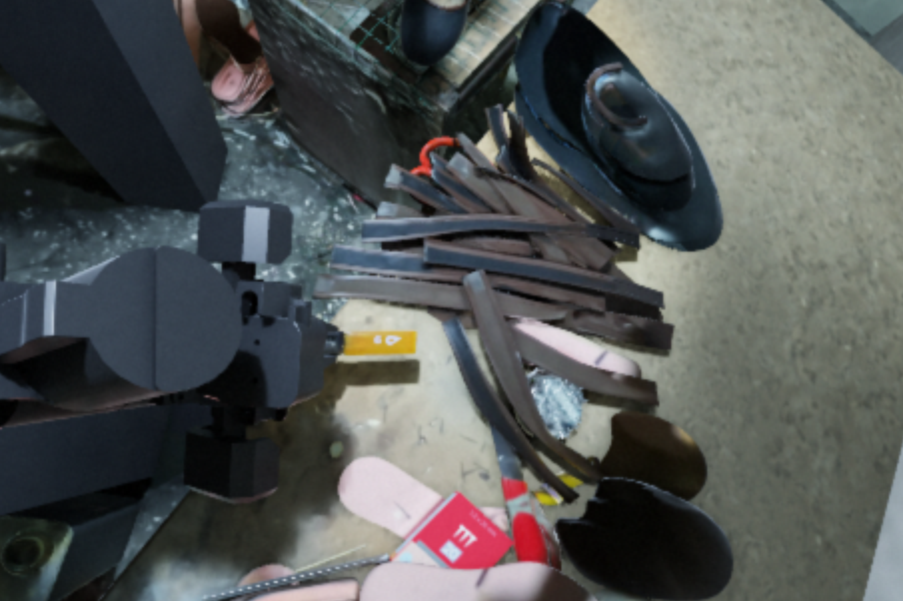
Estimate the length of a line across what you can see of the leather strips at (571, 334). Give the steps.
Physical size ≈ 9.8 cm
Endpoints: (562, 379), (582, 287)
Size in the image = √((582 − 562)² + (379 − 287)²) = 94 px
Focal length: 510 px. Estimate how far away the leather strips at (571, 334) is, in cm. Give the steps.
Distance = focal length × physical size ÷ size in the image = 510 × 9.8 ÷ 94 = 53.2 cm
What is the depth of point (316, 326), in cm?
28.8
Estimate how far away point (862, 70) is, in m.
0.83
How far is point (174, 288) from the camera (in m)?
0.20
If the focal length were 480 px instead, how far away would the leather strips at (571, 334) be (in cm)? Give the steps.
Distance = focal length × physical size ÷ size in the image = 480 × 9.8 ÷ 94 = 50.0 cm
